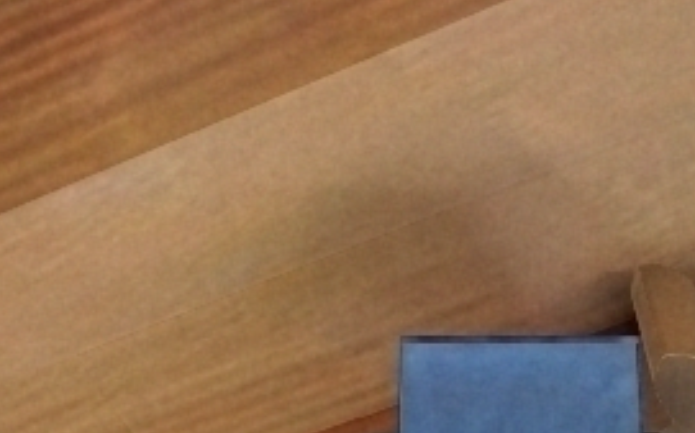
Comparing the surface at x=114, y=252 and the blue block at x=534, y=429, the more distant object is the surface at x=114, y=252.
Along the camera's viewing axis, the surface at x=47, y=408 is 8.9 inches out.
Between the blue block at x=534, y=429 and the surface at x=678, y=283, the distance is 2.4 inches.
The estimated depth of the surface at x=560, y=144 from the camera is 7.7 inches.
